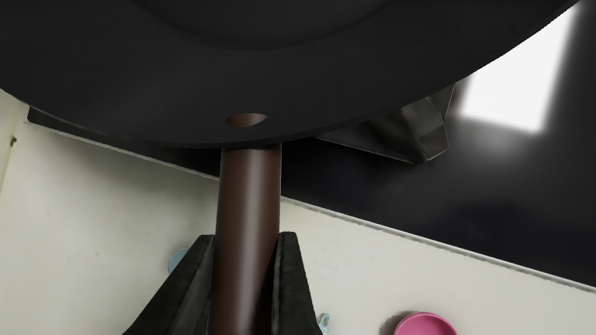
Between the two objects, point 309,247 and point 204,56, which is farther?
point 309,247

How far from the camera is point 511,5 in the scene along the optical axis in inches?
3.68

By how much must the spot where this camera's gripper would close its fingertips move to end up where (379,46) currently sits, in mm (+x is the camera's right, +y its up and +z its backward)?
(41, 63, -14)

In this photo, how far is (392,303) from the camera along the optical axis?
25.4 cm

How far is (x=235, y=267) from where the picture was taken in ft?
0.30

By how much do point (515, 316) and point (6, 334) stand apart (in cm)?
38.6

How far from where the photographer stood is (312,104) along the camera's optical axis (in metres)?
0.10

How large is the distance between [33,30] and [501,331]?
0.30 meters

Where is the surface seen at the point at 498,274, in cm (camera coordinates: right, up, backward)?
(13.4, -7.1, -24.4)

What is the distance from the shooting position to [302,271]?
86 millimetres

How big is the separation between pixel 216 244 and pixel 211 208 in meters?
0.18

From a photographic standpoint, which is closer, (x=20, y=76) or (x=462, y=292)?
(x=20, y=76)

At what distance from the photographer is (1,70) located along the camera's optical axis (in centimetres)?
11.8

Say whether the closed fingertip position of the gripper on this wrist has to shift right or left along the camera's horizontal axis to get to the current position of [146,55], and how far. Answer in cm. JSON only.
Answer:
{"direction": "left", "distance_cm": 4.6}

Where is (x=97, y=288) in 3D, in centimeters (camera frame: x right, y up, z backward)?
(-15.7, -9.4, -28.6)

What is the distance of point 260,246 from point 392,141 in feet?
0.47

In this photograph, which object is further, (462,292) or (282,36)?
(462,292)

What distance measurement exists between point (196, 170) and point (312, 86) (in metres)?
0.17

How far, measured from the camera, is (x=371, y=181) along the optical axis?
9.84 inches

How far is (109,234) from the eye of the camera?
28.4 centimetres

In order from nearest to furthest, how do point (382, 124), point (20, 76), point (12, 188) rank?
point (20, 76), point (382, 124), point (12, 188)

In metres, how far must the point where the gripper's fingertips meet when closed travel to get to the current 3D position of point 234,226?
0.01

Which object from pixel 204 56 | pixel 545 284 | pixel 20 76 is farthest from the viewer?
pixel 545 284

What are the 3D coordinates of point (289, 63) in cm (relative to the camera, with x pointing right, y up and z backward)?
(-0.3, 3.9, -13.7)

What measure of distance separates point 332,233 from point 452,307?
0.309ft

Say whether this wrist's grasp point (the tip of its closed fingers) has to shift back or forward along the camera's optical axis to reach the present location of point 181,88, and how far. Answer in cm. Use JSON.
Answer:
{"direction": "forward", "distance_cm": 2.3}

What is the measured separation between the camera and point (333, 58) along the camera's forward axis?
0.13 metres
